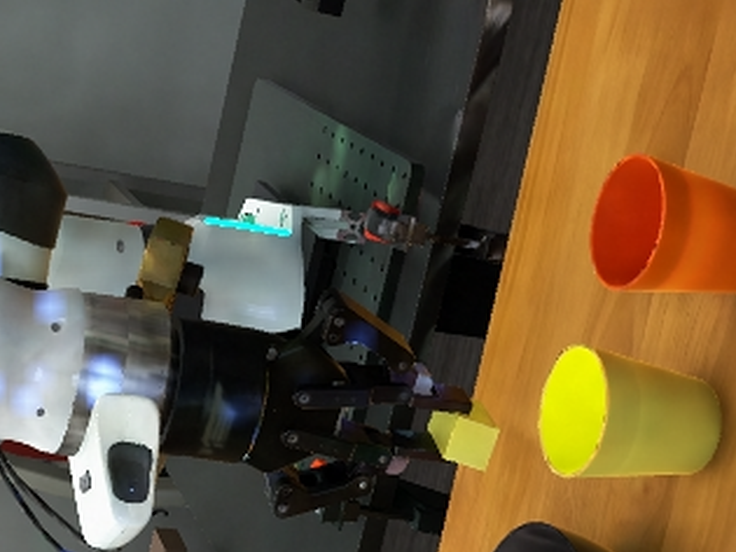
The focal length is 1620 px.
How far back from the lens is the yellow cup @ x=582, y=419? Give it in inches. about 38.1 in
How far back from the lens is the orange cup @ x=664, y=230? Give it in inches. about 34.2 in
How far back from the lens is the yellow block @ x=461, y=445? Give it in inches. about 35.8 in
